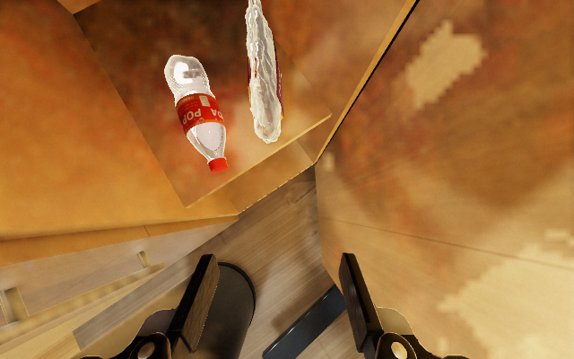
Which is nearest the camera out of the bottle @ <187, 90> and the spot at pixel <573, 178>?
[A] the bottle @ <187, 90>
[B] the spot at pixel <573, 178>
B
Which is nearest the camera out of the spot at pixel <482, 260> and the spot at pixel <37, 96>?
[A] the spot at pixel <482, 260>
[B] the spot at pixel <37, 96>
A
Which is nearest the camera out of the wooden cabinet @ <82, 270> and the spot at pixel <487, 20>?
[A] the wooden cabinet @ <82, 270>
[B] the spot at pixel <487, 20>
B
